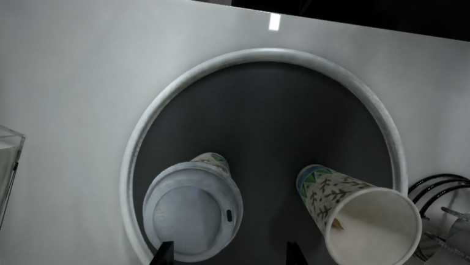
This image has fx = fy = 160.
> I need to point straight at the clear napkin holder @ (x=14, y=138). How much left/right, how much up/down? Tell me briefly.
You'd go 34.3 cm left and 6.9 cm up.
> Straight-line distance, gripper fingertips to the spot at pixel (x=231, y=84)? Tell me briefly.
That's about 19.4 cm.
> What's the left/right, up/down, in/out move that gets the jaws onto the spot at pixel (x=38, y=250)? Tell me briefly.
35.1 cm left, 13.7 cm down and 14.7 cm forward to get there.
